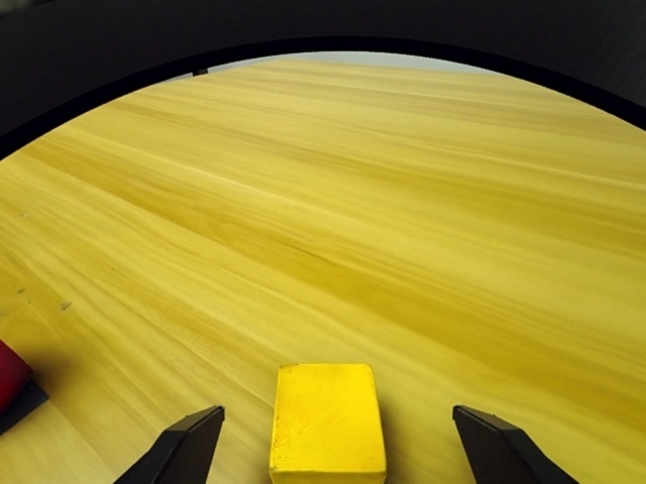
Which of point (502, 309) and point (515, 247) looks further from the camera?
point (515, 247)

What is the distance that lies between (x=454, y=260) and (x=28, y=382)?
0.274 m

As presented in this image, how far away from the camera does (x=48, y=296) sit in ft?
0.704

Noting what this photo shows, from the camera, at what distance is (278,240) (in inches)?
10.32

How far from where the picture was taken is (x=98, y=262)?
0.243 metres

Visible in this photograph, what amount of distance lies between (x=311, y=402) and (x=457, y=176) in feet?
1.022

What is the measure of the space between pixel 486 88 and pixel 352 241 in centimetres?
64.7

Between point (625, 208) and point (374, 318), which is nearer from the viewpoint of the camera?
point (374, 318)

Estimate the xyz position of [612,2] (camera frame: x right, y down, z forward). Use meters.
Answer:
(0.015, -0.012, 0.016)

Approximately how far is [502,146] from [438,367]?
14.38 inches

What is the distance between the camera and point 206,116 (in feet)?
1.802

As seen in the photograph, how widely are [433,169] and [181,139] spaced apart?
1.166 ft

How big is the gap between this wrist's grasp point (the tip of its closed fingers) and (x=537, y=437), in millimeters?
101

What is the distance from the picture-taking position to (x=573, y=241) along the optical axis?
256 millimetres

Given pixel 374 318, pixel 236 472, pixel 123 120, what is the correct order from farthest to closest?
pixel 123 120, pixel 374 318, pixel 236 472

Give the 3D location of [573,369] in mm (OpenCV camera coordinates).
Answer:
(135, 69, 168)

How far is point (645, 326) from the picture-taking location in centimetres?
19.0

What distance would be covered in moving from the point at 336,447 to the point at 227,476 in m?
0.060

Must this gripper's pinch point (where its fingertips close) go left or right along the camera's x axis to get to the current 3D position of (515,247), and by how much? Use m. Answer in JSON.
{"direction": "right", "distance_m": 0.150}

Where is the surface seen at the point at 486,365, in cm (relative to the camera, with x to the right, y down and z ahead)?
(8.9, 6.7, 17.1)

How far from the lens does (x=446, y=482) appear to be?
13.0 cm

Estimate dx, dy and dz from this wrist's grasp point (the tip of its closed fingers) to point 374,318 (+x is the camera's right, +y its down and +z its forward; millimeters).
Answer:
(28, -16, 84)

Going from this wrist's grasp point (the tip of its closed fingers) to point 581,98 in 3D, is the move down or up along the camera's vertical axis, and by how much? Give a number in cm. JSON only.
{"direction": "up", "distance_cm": 7.0}

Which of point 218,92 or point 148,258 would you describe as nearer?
point 148,258

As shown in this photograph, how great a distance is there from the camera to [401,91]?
0.682 m

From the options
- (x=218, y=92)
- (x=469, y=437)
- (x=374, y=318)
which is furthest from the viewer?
(x=218, y=92)

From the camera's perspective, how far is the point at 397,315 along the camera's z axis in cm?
19.9
